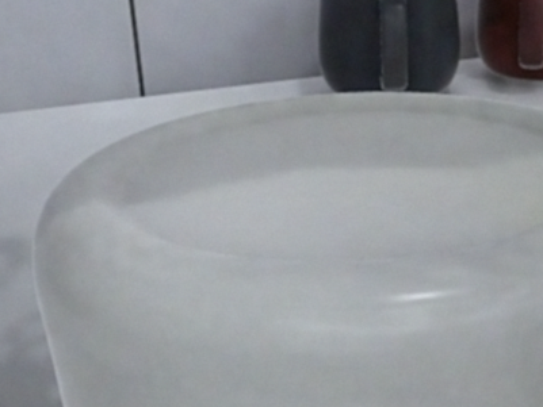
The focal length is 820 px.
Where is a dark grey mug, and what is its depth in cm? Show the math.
Position in the image: (409, 35)
Opposite edges: (318, 22), (459, 22)
Size in pixels = 459 - 318 = 141 px
Real size: about 8.7 cm
Depth = focal length * real size / size in pixels = 820 * 8.7 / 141 = 50.6 cm
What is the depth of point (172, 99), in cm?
57.0
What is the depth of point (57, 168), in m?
0.435
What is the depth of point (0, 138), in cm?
50.1
